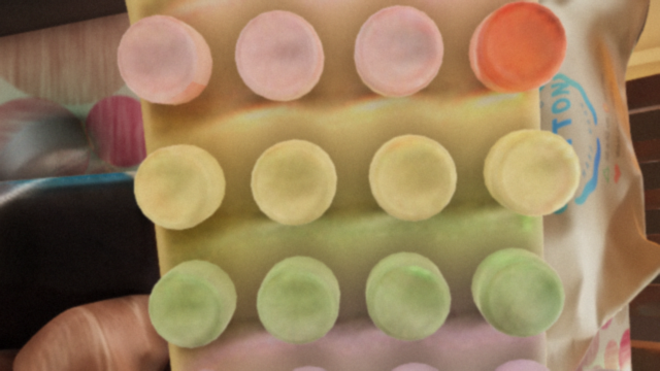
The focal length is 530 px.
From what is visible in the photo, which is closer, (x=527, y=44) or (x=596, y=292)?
(x=527, y=44)

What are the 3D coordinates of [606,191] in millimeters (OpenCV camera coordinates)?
(269, 6, 516)

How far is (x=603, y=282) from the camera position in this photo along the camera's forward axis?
1.632 feet

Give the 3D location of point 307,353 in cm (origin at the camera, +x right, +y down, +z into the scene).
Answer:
(-0.4, 3.0, 9.4)

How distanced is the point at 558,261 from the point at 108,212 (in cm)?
35.3

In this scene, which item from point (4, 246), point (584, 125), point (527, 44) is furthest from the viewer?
point (584, 125)

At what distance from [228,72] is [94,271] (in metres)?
0.192

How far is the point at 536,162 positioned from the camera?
80 millimetres

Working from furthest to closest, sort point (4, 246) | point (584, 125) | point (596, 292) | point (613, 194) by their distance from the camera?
point (613, 194)
point (596, 292)
point (584, 125)
point (4, 246)

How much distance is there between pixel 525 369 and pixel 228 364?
5.1 centimetres

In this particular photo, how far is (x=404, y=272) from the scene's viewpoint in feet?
0.270

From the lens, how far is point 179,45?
0.262 ft

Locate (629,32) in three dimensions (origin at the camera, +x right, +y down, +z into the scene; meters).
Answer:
(0.316, -0.161, 0.559)

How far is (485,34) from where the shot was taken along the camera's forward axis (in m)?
0.078

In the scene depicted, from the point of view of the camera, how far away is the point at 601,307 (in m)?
0.492

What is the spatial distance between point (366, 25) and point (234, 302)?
0.163 feet

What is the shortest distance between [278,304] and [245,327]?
1.3 centimetres

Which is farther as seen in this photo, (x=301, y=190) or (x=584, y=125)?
(x=584, y=125)

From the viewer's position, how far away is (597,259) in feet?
1.619

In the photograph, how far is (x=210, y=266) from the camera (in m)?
0.088

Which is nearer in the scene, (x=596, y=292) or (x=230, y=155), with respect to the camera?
(x=230, y=155)

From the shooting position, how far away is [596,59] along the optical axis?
0.512 meters

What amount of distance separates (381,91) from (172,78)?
0.032 m
